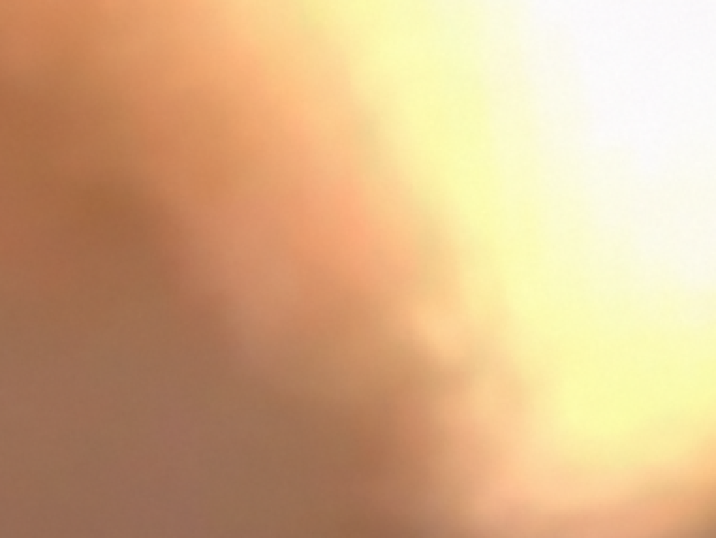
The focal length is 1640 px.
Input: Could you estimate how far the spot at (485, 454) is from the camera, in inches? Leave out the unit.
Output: 6.6
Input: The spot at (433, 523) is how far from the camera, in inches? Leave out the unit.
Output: 6.7
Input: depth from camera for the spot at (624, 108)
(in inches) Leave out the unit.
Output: 6.1
